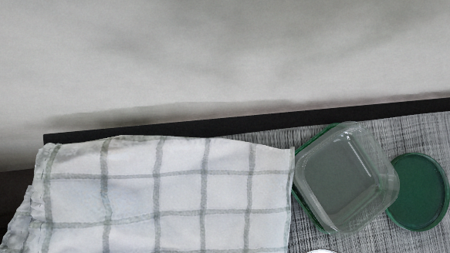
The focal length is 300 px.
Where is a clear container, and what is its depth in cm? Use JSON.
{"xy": [356, 170], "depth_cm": 30.7}
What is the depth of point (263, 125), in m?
0.30
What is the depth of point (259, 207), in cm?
27.1
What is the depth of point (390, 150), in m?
0.33
